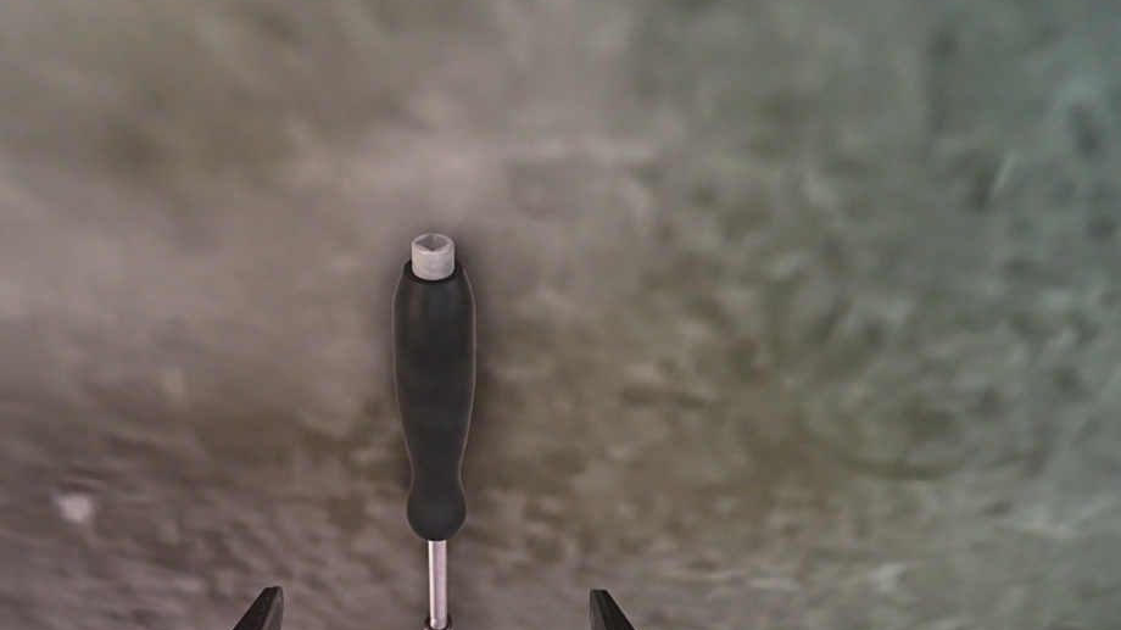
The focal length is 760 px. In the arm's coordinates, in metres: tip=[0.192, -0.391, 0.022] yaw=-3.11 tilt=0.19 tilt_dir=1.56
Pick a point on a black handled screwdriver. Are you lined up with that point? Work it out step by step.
Black handled screwdriver: at (446, 407)
Spot straight below the gripper: (441, 377)
Offset right in the picture ≈ 0.002 m
Offset up in the picture ≈ -0.011 m
Picture right, in the arm's axes = (cos(yaw), sin(yaw)) = (cos(-3.11), sin(-3.11)) = (-1.000, -0.032)
Picture up, in the arm's axes = (-sin(yaw), cos(yaw)) = (0.032, -1.000)
Move = offset right × picture right + offset up × picture up = 0.002 × (-1.000, -0.032) + (-0.011) × (0.032, -1.000) = (-0.002, 0.011) m
Goal = tip + move = (0.192, -0.391) + (-0.002, 0.011) = (0.190, -0.380) m
Length of the move = √((-0.002)² + 0.011²) = 0.011 m
Lined up (within 0.02 m)? 0.011 < 0.02, so yes
